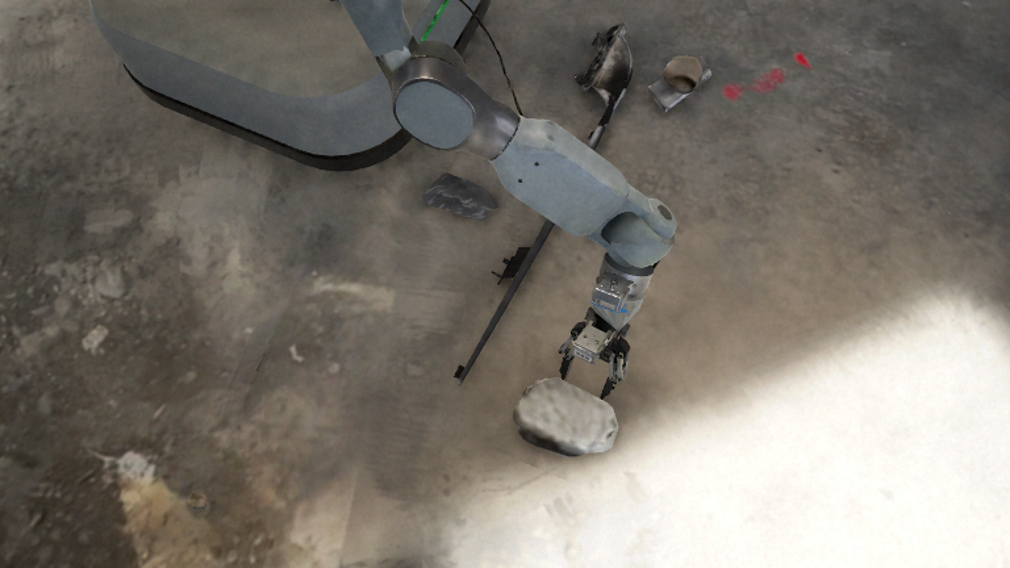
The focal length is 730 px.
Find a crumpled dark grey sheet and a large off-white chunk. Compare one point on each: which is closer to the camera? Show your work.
Crumpled dark grey sheet: at (471, 193), depth: about 134.7 cm
Large off-white chunk: at (595, 424), depth: about 114.3 cm
Depths: 114.3 < 134.7
Closer to the camera: large off-white chunk
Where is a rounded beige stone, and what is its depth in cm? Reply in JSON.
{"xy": [683, 83], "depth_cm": 136.9}
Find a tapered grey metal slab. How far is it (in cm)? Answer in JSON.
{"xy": [664, 100], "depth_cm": 139.4}
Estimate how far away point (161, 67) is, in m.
1.22
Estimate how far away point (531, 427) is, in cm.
115.2
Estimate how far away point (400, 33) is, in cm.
84.7
